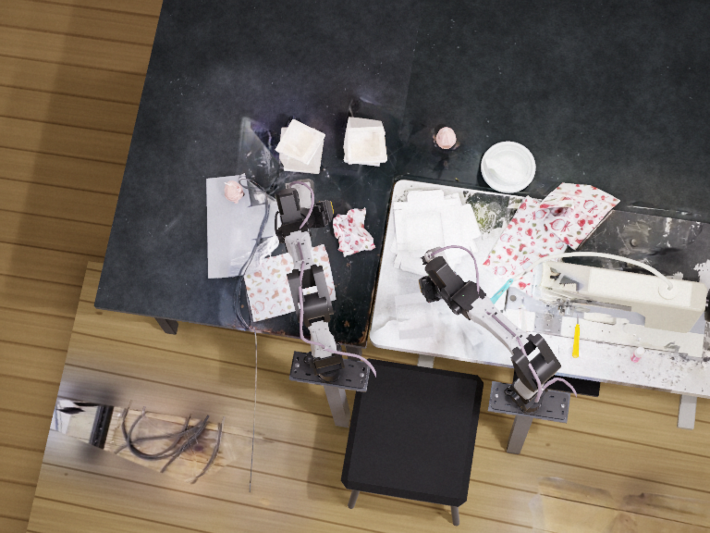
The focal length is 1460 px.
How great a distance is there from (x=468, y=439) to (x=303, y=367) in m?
0.539

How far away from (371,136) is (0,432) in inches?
63.01

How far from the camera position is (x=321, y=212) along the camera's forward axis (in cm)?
388.3

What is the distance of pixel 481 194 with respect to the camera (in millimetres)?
4064

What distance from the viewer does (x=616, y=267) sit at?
398.6 centimetres

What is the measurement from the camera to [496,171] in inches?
161.50

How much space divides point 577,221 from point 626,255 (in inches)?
6.41

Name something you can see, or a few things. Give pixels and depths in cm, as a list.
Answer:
- white lid (517, 167): 410.3 cm
- sewing machine (622, 292): 371.3 cm
- grey plastic packaging (243, 220): 409.4 cm

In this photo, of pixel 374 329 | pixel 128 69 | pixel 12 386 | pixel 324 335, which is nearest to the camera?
pixel 324 335

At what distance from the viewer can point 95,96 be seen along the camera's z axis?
16.343ft

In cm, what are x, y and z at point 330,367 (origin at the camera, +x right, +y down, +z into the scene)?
(-6.4, 26.6, 384.3)

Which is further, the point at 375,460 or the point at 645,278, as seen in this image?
the point at 375,460

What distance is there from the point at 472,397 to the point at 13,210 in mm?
1739

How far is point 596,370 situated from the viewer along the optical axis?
390.7 centimetres

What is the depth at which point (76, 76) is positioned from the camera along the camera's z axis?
500.6 cm

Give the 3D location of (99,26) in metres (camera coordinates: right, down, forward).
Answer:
(-0.885, -0.831, 5.057)

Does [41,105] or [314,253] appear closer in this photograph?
[314,253]

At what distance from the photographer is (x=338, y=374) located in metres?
3.885
